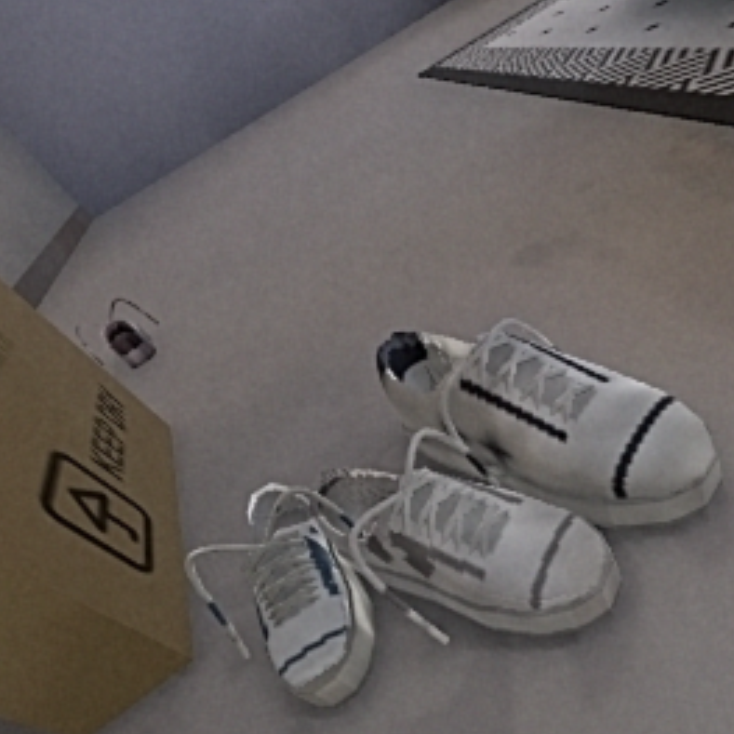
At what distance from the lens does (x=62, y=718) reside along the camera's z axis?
0.41 metres

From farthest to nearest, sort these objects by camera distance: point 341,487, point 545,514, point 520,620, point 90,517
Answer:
1. point 90,517
2. point 341,487
3. point 545,514
4. point 520,620

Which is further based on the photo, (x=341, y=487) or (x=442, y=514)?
(x=341, y=487)

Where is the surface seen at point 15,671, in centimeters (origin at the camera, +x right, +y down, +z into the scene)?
(-22.2, 21.2, 38.5)

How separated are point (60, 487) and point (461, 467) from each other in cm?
31.0

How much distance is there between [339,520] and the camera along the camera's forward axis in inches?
15.21

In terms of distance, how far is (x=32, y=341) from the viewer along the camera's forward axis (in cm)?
65.2

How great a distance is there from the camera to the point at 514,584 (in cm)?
26.5

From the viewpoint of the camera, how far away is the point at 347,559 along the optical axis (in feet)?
1.24

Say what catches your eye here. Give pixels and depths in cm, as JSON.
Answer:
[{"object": "big carton", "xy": [37, 537], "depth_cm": 40.5}, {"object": "white trainer", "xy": [671, 475], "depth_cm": 26.5}]

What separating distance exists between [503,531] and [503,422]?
7.4cm

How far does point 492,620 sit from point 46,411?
444 millimetres

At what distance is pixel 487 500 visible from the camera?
0.31m

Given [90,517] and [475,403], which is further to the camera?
[90,517]

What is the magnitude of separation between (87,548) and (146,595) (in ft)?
0.18

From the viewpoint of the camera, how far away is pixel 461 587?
0.928 ft

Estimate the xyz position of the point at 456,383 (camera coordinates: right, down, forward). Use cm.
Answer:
(6.5, 1.9, 36.1)

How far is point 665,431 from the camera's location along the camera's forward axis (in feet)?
0.92
